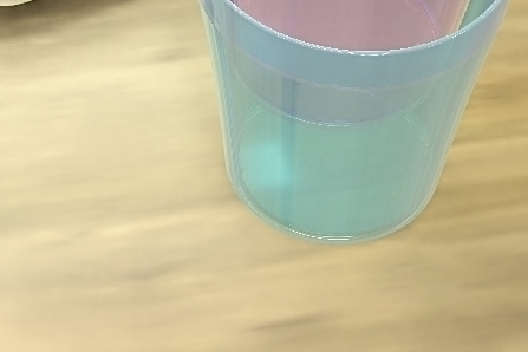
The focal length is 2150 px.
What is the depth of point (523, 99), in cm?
57.4
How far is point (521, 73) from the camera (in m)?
0.58
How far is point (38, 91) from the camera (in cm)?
57.5
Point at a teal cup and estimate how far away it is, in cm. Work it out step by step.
Pixel: (386, 129)
Edge pixels: (211, 66), (477, 79)
Size in pixels = √((477 − 211)² + (79 − 66)²) = 266 px
Real size ≈ 6.2 cm
Distance from the camera = focal length × real size / size in pixels = 2150 × 6.2 / 266 = 50.1 cm
